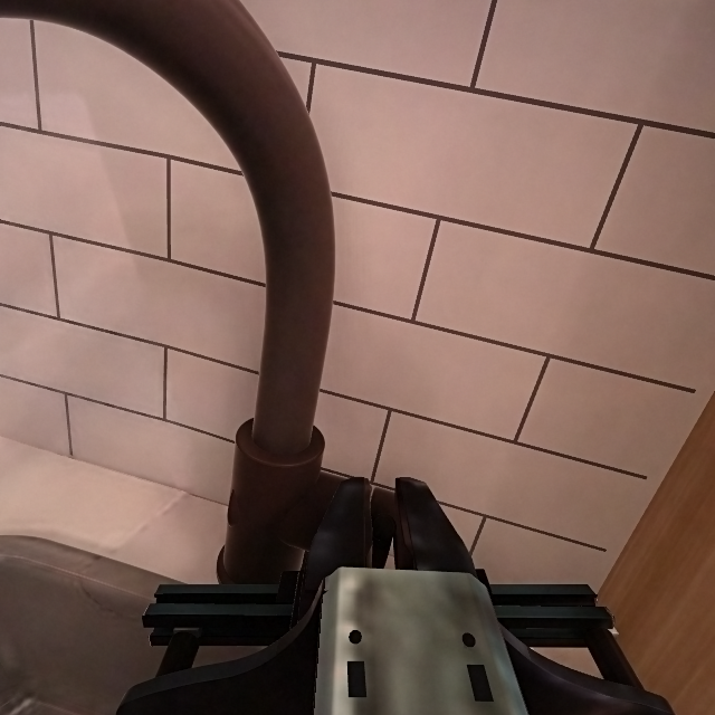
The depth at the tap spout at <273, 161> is 104 mm.
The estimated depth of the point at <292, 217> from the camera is 115 mm.
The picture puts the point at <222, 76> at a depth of 86 mm.
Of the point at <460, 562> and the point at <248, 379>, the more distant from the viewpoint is the point at <248, 379>.
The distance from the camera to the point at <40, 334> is 200 mm.
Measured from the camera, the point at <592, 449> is 169 mm away.
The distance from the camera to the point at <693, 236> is 137 mm.
